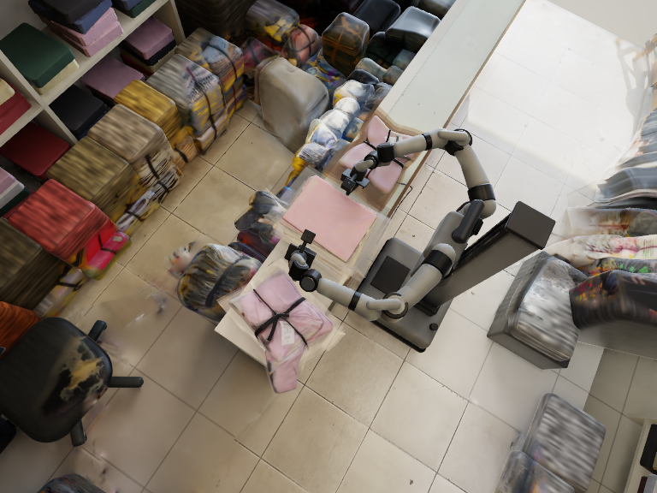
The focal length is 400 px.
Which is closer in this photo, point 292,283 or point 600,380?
point 292,283

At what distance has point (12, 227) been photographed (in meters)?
1.87

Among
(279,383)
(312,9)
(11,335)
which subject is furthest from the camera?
(312,9)

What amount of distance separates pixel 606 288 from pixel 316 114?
177.6 centimetres

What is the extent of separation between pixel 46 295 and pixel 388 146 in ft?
6.18

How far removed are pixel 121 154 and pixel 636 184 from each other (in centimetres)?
293.8

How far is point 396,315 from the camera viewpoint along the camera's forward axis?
1.26 metres

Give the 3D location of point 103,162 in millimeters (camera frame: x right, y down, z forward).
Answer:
(-1136, -425, 2009)

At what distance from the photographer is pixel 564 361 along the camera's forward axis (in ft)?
6.92

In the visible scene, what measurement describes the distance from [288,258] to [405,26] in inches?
63.88

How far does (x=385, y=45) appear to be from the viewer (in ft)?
7.41

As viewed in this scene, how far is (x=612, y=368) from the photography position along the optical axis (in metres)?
2.35

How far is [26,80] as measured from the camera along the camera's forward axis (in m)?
1.84

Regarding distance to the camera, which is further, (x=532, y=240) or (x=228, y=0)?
(x=228, y=0)

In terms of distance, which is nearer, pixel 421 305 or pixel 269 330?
pixel 269 330

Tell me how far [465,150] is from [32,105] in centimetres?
197.8

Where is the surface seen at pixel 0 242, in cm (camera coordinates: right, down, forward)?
(-150.7, -1.8, 183.1)

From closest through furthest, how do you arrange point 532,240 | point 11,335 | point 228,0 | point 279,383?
point 532,240 < point 279,383 < point 11,335 < point 228,0

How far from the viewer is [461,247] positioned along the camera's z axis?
147.0 cm

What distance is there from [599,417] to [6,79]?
11.493ft

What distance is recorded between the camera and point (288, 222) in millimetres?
1541

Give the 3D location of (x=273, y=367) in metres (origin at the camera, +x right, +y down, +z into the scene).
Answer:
(-0.190, 0.416, 1.371)

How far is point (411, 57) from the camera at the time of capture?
7.410 feet
